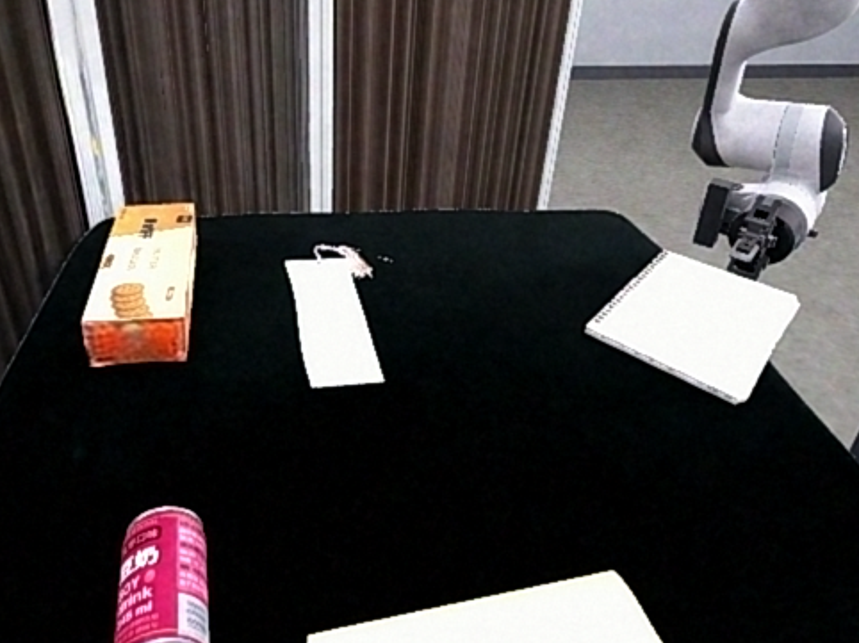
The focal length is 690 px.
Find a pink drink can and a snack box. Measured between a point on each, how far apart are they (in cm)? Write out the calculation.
Pink drink can: pixel (177, 569), depth ~ 40.3 cm
Snack box: pixel (157, 260), depth ~ 69.5 cm
Gap across the image ~ 19.0 cm
Depth gap = 69.5 - 40.3 = 29.2 cm
Total distance = sqrt(gap across the image**2 + depth gap**2) = sqrt(19.0**2 + 29.2**2) = 34.8 cm
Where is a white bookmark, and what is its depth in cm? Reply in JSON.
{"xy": [316, 285], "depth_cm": 75.3}
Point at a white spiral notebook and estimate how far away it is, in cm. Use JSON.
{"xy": [726, 316], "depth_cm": 70.7}
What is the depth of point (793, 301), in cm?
73.3
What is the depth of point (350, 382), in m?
0.618
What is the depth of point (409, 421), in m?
0.580
